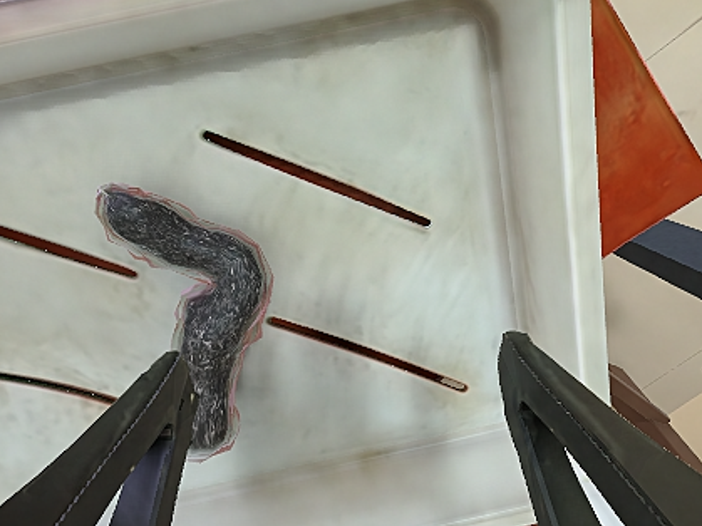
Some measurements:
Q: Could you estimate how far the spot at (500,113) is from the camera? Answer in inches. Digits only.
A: 8
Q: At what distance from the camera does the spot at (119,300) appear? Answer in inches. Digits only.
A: 9
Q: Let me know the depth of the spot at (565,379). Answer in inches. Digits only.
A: 3
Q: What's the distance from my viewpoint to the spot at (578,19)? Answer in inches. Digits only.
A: 6
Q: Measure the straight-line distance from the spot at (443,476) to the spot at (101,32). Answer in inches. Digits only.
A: 11
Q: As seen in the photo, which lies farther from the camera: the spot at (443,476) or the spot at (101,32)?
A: spot at (443,476)
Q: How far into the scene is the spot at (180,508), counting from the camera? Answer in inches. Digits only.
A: 11
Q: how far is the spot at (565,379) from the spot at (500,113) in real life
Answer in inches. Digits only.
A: 6
